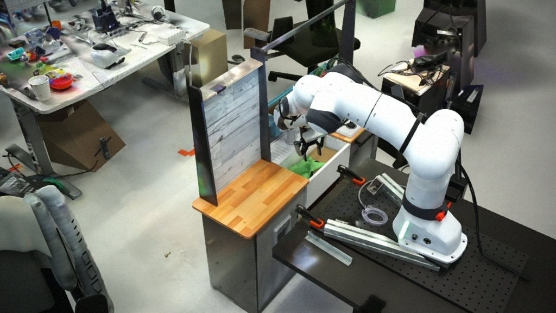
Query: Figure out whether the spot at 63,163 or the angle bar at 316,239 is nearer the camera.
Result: angle bar at 316,239
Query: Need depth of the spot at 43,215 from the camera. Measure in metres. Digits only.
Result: 1.41
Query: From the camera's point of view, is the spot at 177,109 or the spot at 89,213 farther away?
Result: spot at 177,109
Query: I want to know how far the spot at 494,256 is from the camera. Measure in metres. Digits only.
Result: 1.55
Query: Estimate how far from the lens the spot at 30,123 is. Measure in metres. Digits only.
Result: 2.69
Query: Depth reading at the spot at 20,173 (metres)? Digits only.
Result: 2.92
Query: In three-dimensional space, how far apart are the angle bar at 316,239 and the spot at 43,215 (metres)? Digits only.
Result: 0.81
